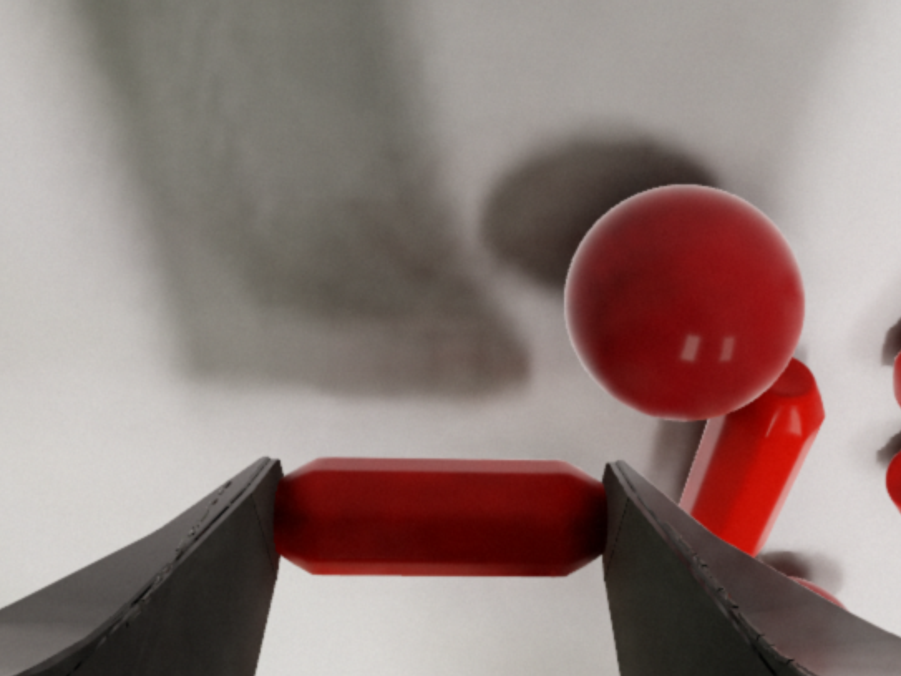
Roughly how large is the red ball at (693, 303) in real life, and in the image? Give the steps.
Actual size ≈ 3.2 cm
Edges: (564, 303), (804, 303)
Size in pixels = 804 - 564 = 240 px
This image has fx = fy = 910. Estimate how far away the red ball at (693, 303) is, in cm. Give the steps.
Depth = focal length * actual size / size in pixels = 910 * 3.2 / 240 = 12.1 cm
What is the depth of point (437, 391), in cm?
16.9
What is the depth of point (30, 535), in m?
0.198
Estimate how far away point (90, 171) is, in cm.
13.5
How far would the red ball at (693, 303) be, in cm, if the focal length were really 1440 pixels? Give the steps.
Depth = focal length * actual size / size in pixels = 1440 * 3.2 / 240 = 19.2 cm
